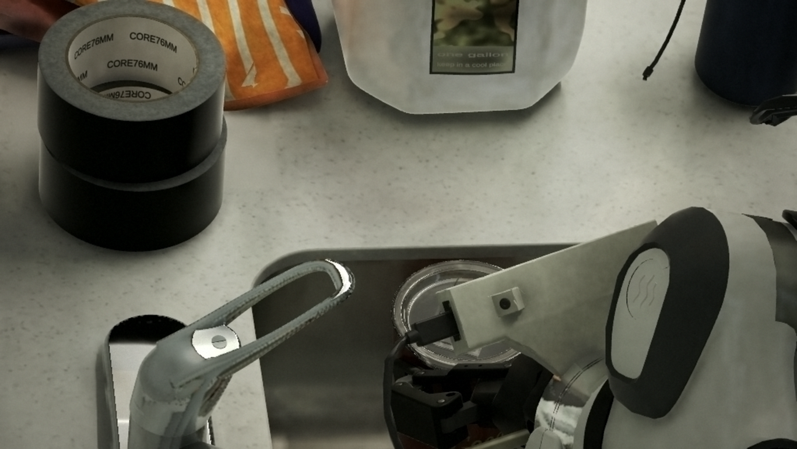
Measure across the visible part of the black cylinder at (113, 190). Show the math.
Physical size: about 11.2 cm
Endpoints: (41, 200), (224, 177)
Size in pixels = sqrt((224 - 41)^2 + (200 - 177)^2) = 184 px
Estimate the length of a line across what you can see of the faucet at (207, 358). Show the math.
Physical size: about 13.4 cm
Endpoints: (136, 422), (321, 258)
Size in pixels = sqrt((321 - 136)^2 + (422 - 258)^2) = 247 px
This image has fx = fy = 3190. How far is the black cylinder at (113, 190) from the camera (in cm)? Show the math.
Depth = focal length * physical size / size in pixels = 3190 * 11.2 / 184 = 194.2 cm
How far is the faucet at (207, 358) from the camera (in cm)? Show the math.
Depth = focal length * physical size / size in pixels = 3190 * 13.4 / 247 = 173.1 cm
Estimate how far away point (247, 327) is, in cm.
188.7
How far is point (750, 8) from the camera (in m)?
2.024
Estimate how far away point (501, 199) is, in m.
1.991
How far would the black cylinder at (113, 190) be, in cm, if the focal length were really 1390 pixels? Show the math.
Depth = focal length * physical size / size in pixels = 1390 * 11.2 / 184 = 84.6 cm
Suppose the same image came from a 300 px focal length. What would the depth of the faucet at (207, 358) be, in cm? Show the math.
Depth = focal length * physical size / size in pixels = 300 * 13.4 / 247 = 16.3 cm
